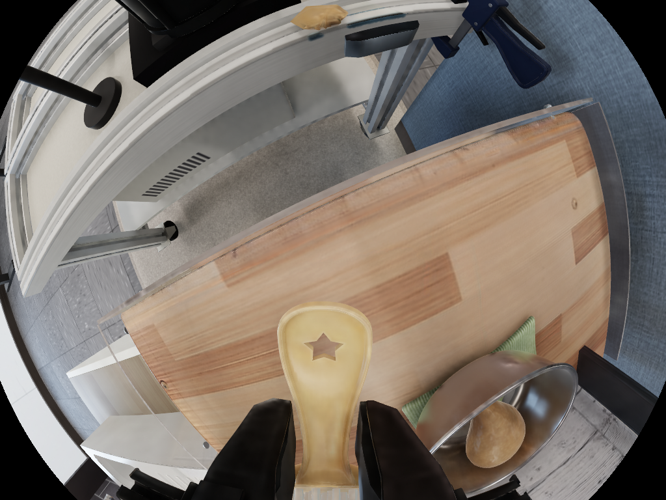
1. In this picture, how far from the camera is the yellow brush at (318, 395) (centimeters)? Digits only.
6.9
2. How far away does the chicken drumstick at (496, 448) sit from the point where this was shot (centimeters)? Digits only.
9.3
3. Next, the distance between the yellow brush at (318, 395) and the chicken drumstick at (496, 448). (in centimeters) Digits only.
13.3
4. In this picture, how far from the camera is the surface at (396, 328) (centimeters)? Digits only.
12.6
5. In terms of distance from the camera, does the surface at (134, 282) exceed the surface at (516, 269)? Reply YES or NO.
YES
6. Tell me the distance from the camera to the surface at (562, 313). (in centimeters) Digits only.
12.6
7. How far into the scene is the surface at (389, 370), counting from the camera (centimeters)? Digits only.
13.0
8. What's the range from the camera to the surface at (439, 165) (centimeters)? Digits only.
11.4
